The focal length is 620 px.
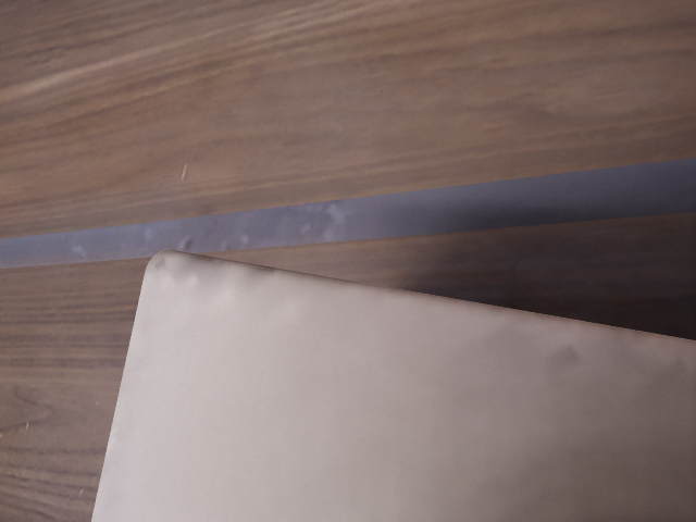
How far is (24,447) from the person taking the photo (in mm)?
323

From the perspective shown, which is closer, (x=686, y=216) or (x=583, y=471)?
(x=583, y=471)

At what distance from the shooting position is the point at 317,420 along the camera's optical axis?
0.12 m

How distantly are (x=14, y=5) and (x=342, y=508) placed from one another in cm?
40.1

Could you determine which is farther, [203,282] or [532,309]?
[532,309]

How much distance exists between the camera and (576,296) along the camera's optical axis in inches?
8.09

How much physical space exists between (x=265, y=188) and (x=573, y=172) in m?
0.13

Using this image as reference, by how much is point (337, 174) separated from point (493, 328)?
0.529 ft

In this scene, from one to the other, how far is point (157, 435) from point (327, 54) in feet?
0.61

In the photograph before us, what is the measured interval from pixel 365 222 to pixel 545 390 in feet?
0.50

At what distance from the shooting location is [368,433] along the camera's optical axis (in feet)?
0.37

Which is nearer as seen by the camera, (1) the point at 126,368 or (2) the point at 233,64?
(1) the point at 126,368

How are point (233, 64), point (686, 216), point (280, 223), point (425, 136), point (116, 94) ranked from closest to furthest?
1. point (686, 216)
2. point (425, 136)
3. point (280, 223)
4. point (233, 64)
5. point (116, 94)

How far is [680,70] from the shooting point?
20.1cm

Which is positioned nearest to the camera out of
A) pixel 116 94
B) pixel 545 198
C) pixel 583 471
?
pixel 583 471

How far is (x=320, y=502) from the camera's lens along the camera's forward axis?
116 millimetres

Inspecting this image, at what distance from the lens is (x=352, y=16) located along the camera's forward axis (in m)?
0.27

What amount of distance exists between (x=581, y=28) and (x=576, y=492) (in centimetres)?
17.6

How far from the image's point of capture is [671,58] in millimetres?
203

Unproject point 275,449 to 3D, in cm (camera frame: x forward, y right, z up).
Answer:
(12.2, -1.4, -3.7)

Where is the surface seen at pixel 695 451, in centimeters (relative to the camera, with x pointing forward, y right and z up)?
(8.9, 5.0, -2.8)

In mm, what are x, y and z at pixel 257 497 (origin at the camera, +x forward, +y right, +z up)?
(123, -18, -47)

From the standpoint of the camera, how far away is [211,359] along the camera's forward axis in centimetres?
13.3
